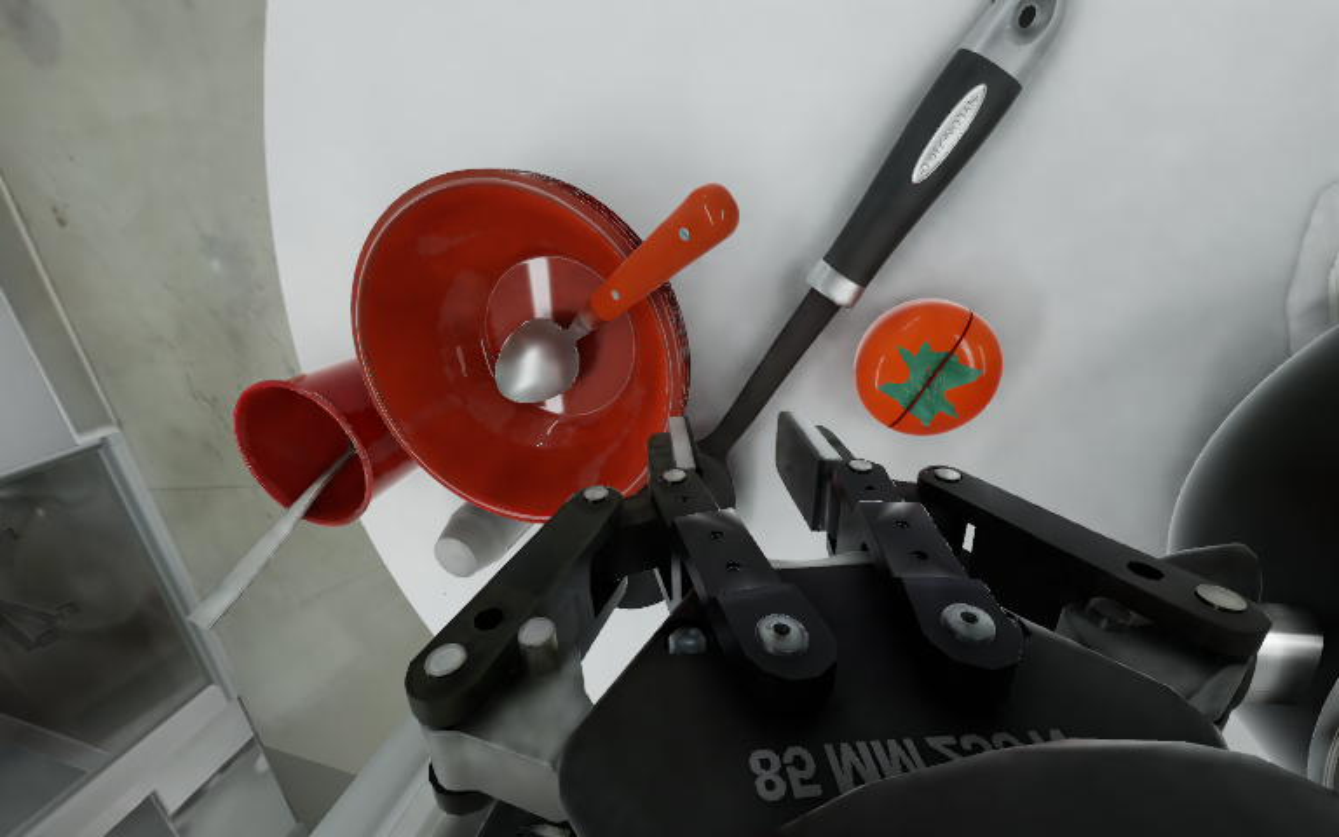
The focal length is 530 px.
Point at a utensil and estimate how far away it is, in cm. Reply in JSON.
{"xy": [264, 546], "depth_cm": 28.8}
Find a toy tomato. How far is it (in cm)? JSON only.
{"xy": [973, 381], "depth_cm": 21.4}
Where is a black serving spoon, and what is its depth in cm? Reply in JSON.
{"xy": [924, 136], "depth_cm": 19.9}
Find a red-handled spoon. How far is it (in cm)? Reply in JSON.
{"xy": [541, 367], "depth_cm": 28.8}
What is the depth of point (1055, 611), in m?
0.100
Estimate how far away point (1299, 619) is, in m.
0.152
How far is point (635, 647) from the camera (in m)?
0.384
